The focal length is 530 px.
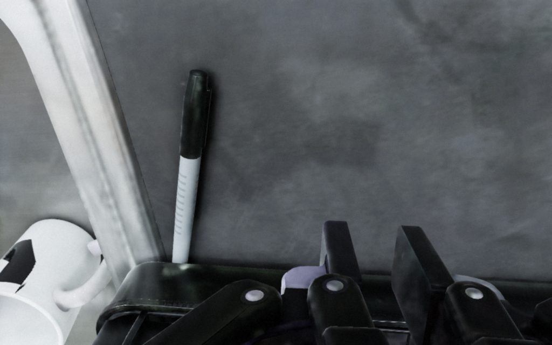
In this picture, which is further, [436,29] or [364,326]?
[436,29]

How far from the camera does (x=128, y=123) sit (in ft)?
0.99

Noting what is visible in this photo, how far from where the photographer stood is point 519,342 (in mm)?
99

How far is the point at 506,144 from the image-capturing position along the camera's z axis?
0.29 m

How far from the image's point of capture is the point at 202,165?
0.31m

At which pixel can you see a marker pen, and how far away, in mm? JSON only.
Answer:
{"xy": [190, 189], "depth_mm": 310}

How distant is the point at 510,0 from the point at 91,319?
0.49 m

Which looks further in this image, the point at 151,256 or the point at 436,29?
the point at 151,256

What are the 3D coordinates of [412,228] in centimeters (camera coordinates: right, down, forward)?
(4.1, 1.7, 16.0)

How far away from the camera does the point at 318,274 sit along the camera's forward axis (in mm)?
137

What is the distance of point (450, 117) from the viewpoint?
0.28 m

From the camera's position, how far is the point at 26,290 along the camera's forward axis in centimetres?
43.5

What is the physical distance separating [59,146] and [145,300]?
22.1 cm

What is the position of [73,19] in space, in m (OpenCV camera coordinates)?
(-0.102, -0.077, 0.267)

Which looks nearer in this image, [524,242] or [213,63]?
[213,63]

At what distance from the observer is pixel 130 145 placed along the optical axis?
0.31 metres

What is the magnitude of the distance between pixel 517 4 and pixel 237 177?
17.2 cm

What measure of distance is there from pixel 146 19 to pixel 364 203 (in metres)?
0.16
